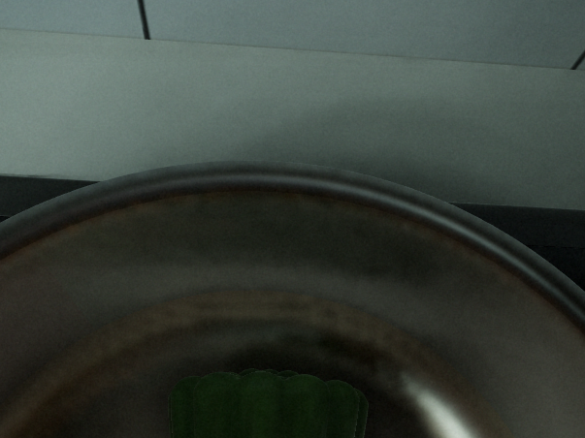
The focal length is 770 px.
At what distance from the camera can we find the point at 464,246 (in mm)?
103

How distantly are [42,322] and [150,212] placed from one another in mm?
30

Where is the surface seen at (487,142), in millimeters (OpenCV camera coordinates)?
(43, -17, 170)

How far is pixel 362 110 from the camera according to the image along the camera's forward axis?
0.171 metres

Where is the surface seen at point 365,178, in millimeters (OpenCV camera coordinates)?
(10, -5, 103)

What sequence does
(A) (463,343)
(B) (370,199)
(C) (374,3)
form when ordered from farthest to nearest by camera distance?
(C) (374,3) > (A) (463,343) > (B) (370,199)

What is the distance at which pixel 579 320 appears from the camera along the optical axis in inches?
3.91

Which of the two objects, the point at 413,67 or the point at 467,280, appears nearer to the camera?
the point at 467,280

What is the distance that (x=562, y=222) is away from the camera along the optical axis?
0.161 m

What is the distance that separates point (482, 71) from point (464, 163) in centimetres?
2.4

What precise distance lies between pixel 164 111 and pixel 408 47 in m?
0.056

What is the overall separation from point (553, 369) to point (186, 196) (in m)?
0.058

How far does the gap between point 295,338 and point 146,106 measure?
61 millimetres

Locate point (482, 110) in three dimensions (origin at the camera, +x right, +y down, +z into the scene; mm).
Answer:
(43, -24, 173)

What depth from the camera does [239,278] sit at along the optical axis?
134 mm

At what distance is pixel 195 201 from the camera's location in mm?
104

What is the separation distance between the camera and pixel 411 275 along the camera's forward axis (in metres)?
0.118

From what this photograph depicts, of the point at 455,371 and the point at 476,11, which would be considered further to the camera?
the point at 476,11

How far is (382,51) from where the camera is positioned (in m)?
0.174

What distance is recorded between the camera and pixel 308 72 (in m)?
0.173

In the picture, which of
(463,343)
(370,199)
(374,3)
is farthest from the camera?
(374,3)

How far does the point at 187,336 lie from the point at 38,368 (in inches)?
1.05

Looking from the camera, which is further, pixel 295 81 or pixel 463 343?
pixel 295 81
